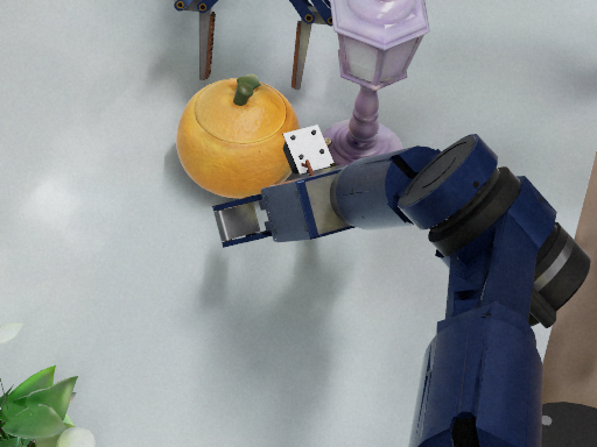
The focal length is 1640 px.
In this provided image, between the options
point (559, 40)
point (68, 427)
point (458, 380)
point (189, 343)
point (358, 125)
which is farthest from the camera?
point (559, 40)

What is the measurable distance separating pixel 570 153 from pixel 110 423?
0.47 m

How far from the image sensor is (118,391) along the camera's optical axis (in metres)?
1.18

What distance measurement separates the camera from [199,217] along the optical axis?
1.30 metres

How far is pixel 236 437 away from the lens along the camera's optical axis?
1163 millimetres

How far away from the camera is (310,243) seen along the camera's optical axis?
1289 millimetres

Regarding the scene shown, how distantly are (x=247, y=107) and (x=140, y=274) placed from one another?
15.5 cm

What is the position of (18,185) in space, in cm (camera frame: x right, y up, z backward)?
(-22.4, 3.0, -130.9)

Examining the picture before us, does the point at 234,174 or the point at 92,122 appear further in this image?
the point at 92,122

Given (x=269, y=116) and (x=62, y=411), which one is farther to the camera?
(x=269, y=116)

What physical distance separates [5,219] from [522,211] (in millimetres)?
503

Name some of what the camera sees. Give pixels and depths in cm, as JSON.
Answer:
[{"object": "orange jar", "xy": [210, 168], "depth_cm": 128.1}]

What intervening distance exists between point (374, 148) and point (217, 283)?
18.0 cm

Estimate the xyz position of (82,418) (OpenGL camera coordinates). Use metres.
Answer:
(-0.154, -0.139, -1.164)

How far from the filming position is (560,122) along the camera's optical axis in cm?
140.1

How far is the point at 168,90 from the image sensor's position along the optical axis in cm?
139.4

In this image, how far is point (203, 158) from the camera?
4.200 ft

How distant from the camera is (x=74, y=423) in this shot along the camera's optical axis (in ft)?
3.81
